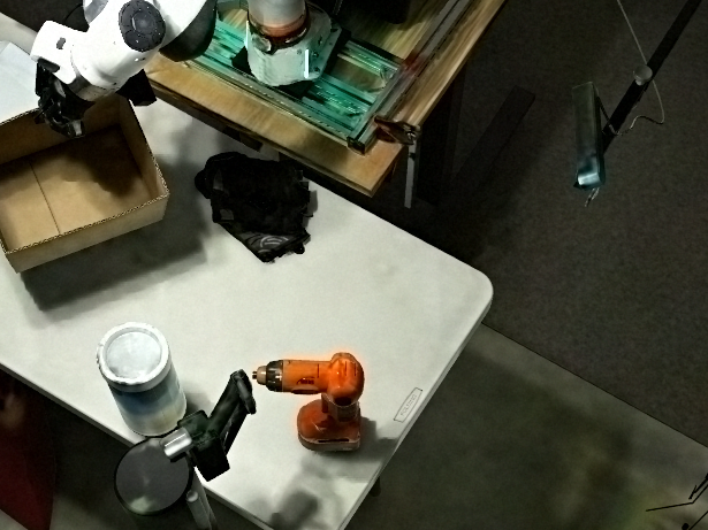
The distance from the camera to the brown box near [43, 222] is 1.97 m.
From where the picture was taken, the orange cordless drill near [335, 404] is about 1.65 m away.
In this photo, of the point at [570, 198] and the point at [326, 224], the one closer to the camera is the point at [326, 224].
